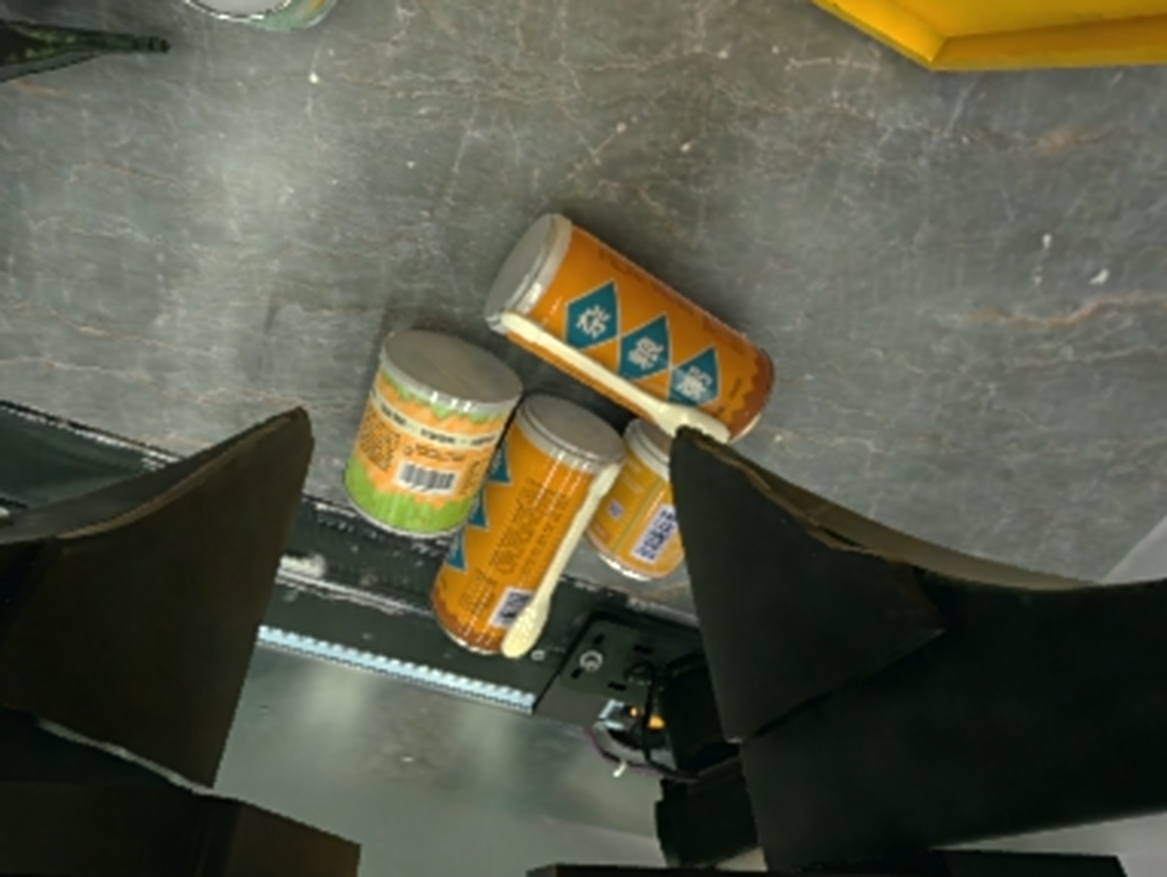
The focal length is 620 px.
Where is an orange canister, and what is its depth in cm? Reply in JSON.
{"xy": [707, 371], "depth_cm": 31.3}
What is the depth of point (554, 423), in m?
0.345
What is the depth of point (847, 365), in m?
0.390
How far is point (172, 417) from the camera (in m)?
0.378
